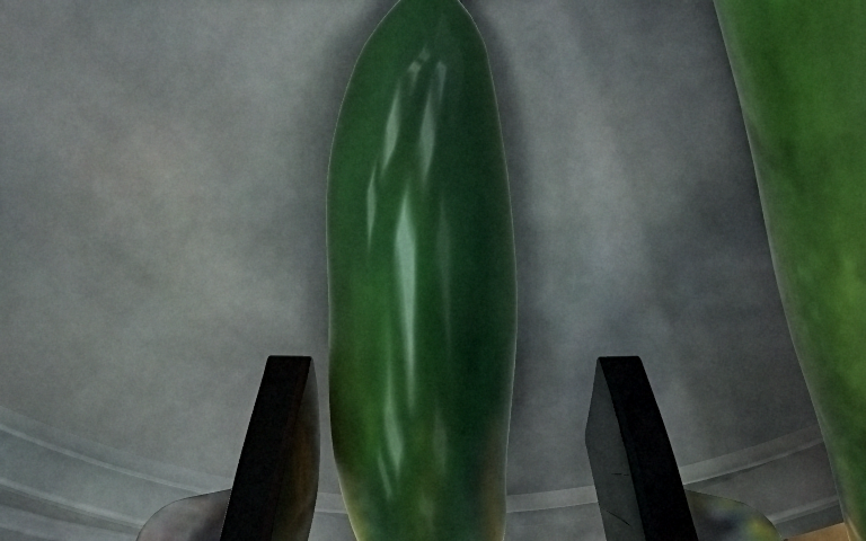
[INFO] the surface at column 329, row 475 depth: 0.163 meters
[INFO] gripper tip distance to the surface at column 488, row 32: 0.058 meters
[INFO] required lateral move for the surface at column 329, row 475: left
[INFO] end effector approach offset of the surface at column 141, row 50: 0.014 meters
